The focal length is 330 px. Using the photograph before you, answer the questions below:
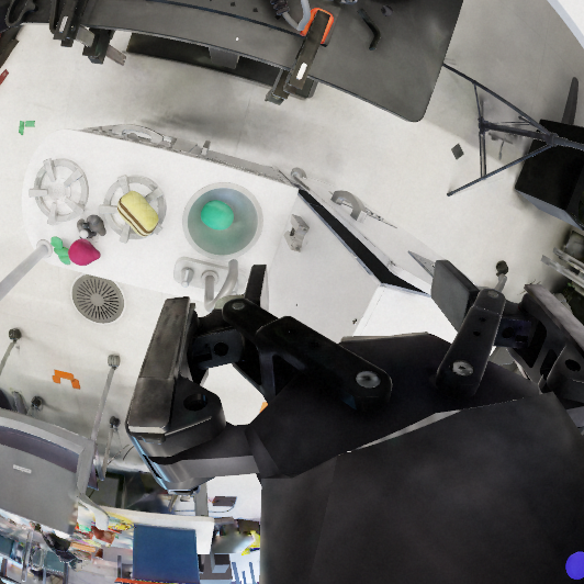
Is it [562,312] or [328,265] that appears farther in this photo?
[328,265]

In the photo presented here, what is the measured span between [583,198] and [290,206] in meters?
1.297

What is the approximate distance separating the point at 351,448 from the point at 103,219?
2.203ft

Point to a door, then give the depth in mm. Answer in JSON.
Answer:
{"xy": [344, 203], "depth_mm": 573}

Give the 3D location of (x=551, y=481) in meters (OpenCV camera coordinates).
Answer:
(0.033, 0.025, 0.027)

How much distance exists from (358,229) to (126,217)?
0.404 meters

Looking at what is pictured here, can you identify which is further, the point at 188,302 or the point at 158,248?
the point at 158,248

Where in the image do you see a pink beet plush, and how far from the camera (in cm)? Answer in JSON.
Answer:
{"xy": [77, 250], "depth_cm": 55.0}

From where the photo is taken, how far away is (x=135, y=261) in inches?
25.07

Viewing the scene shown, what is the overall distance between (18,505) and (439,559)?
117.1cm

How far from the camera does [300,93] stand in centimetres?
88.2

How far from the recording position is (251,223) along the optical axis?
0.677 meters

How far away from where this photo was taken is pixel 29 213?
20.64 inches

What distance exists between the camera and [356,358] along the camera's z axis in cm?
8.1

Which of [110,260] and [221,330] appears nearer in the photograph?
[221,330]

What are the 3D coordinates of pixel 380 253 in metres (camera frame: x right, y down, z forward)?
(0.093, -0.040, 0.333)

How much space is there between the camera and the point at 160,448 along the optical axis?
0.213 ft

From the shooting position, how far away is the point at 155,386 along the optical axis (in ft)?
0.240

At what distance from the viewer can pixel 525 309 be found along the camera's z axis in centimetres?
10.7
